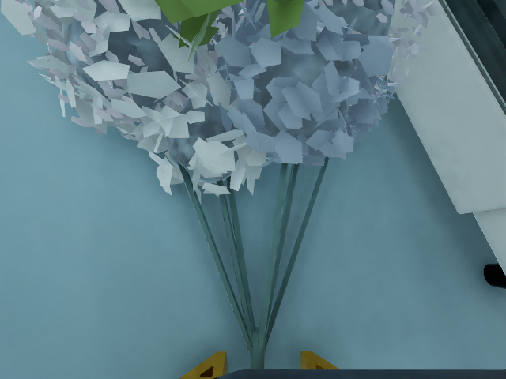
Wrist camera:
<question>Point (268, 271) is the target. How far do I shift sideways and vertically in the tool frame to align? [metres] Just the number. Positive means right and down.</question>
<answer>[0.001, -0.042]</answer>
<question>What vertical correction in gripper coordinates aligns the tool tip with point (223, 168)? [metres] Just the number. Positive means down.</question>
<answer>-0.083</answer>
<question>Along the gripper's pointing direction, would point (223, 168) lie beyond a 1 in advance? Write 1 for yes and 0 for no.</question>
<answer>0</answer>
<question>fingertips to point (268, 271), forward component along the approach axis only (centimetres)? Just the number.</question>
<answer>0.6</answer>
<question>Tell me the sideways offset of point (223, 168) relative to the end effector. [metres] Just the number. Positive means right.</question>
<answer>-0.015</answer>
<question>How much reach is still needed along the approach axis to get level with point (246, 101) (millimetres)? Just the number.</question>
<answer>15</answer>
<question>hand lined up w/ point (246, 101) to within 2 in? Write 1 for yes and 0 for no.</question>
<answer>0</answer>
